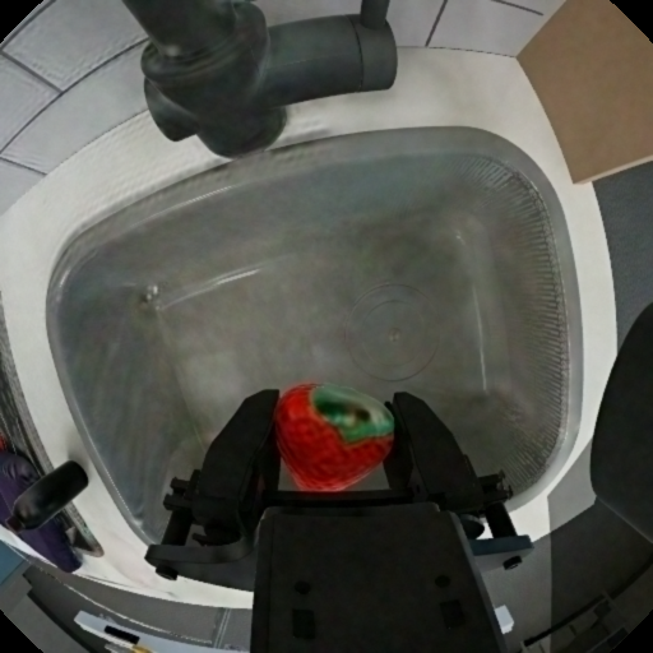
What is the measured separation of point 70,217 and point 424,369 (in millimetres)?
208

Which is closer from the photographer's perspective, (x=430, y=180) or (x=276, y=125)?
(x=276, y=125)

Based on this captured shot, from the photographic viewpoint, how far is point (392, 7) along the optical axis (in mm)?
63

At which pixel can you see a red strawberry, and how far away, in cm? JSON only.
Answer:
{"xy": [311, 422], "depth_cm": 8.0}

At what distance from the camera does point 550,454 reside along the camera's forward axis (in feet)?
0.36

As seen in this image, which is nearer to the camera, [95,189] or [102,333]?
[95,189]

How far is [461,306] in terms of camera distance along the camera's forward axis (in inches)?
6.63

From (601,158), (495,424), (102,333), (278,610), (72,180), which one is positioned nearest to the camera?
(278,610)

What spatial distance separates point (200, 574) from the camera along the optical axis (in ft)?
0.16

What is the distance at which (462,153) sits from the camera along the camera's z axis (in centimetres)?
9.3

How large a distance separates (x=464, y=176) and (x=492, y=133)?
0.03 m

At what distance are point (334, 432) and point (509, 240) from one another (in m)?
0.13

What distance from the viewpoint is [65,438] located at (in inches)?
4.29

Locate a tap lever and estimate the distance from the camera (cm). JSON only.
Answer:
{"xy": [369, 35], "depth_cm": 5.3}

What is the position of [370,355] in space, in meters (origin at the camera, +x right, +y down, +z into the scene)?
(0.026, 0.017, 0.171)

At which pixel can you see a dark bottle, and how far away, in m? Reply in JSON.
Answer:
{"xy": [74, 475], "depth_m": 0.101}

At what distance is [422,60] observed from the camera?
8.9 centimetres

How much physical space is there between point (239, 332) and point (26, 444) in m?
0.17

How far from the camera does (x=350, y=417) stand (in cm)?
8.0

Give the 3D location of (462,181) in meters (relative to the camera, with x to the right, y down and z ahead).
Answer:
(0.063, -0.067, 0.117)
